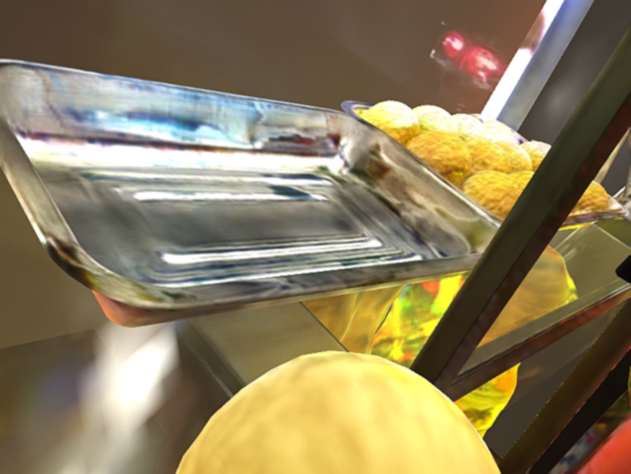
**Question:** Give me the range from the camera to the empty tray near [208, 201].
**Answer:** 345 mm

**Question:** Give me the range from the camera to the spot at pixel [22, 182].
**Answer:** 217 mm

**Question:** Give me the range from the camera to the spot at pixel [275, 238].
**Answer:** 341 mm

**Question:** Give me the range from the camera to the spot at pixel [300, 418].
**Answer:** 80 mm

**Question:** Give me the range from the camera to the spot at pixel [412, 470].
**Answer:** 74 mm

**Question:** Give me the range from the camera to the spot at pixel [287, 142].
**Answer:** 431 mm

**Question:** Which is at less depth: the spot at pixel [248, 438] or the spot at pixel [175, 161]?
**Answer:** the spot at pixel [248, 438]

